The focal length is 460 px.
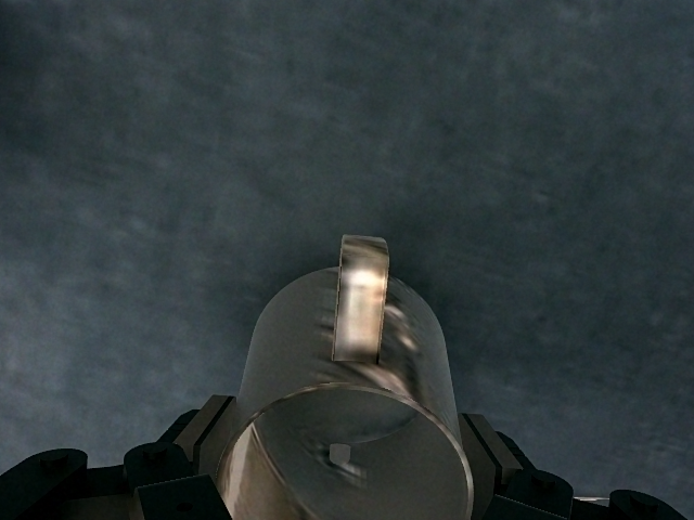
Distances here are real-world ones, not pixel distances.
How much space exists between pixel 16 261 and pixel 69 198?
37 mm

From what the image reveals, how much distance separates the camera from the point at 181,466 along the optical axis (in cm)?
9.6

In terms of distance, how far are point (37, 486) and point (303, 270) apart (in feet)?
0.388

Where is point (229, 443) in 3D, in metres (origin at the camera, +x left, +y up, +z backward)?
(0.028, -0.044, -0.109)

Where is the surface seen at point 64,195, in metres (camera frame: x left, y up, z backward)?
(0.112, 0.026, -0.183)

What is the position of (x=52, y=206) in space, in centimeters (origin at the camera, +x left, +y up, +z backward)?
(11.8, 2.2, -18.5)

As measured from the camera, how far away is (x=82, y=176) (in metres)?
0.181

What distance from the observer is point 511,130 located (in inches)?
6.83

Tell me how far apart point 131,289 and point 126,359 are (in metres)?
0.033

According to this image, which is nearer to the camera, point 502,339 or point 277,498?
point 277,498

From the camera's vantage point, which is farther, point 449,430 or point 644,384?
point 644,384

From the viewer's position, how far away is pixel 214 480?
0.123 m

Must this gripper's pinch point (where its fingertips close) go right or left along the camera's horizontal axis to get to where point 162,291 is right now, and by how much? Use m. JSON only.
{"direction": "left", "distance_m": 0.077}

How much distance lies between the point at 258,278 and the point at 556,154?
0.417 ft

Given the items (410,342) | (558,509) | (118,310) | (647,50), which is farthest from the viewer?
(118,310)

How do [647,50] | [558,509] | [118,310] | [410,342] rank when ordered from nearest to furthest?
1. [558,509]
2. [410,342]
3. [647,50]
4. [118,310]

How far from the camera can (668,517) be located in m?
0.091

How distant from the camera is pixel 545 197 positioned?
18.0 cm

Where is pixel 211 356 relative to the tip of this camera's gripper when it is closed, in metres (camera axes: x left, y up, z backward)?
(0.058, 0.013, -0.056)

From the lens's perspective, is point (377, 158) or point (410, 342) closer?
point (410, 342)

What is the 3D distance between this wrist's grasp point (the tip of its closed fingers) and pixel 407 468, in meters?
0.034

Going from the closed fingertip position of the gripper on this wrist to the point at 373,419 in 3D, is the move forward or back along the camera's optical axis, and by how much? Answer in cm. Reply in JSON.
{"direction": "forward", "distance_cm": 4.5}

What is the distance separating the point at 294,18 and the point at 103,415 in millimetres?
188

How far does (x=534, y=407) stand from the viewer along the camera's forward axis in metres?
0.205

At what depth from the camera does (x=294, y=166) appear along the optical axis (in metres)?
0.179

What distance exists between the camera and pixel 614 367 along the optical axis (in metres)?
0.199

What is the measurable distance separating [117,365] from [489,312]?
163 millimetres
